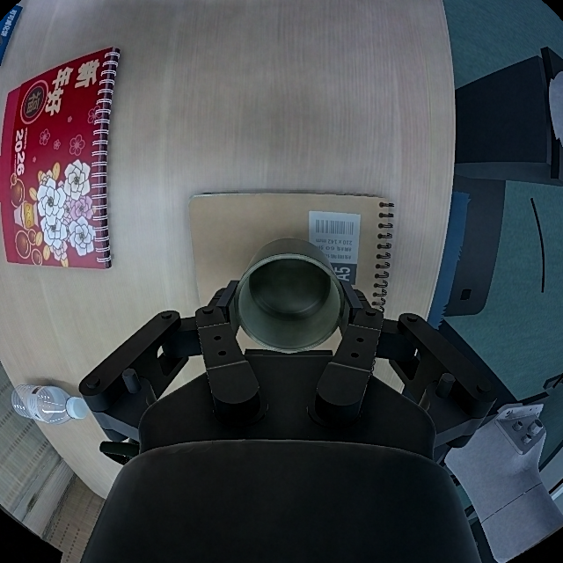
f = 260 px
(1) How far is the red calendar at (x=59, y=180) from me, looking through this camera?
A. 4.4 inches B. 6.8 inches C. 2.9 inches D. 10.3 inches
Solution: B. 6.8 inches
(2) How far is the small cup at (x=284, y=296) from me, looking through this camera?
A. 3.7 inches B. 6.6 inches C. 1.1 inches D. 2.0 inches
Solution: B. 6.6 inches
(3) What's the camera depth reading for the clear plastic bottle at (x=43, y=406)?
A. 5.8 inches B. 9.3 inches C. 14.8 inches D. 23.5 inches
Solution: B. 9.3 inches
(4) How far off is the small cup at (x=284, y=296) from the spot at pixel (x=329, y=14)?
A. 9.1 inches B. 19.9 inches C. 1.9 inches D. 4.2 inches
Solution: A. 9.1 inches
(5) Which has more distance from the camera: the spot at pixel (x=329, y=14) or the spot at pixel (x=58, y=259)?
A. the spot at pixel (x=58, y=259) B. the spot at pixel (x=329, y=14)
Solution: A. the spot at pixel (x=58, y=259)
